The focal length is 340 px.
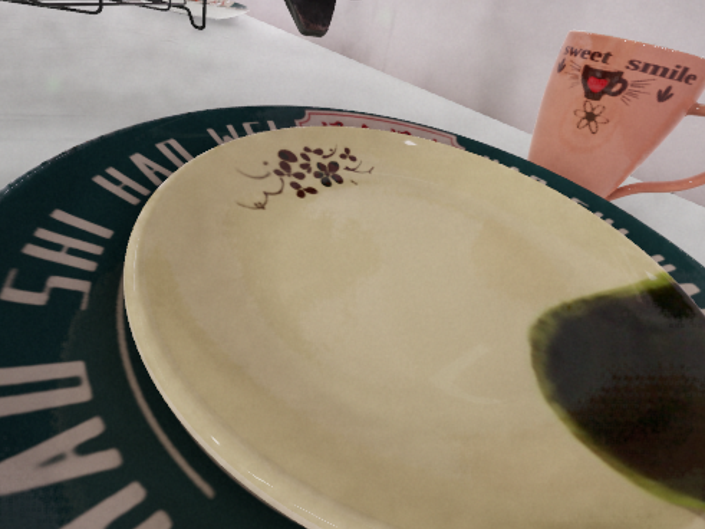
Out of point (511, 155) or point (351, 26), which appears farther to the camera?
point (351, 26)

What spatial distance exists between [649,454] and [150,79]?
0.988 feet

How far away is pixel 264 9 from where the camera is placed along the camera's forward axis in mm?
682

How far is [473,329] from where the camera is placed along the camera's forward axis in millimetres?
88

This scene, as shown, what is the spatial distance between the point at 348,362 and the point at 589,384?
0.06m

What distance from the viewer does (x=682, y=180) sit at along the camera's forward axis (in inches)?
5.90

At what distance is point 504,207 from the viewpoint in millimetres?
139

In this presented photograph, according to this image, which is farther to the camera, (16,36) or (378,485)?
(16,36)

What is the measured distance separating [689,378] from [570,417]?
0.03m

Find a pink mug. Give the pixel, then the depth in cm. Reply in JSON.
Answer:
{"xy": [635, 114], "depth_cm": 13.3}

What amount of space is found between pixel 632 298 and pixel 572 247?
28 mm

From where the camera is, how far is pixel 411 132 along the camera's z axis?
0.561ft

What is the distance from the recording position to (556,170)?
0.557 ft

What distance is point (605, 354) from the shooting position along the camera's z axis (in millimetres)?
86

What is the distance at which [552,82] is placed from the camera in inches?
6.21

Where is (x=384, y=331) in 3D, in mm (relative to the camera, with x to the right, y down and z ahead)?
(9, 14, 84)

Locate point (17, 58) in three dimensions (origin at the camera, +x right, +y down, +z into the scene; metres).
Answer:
(-0.206, -0.133, 0.213)

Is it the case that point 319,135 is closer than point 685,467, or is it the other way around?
point 685,467

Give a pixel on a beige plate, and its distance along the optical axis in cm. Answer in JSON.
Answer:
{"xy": [460, 416], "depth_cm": 7.0}
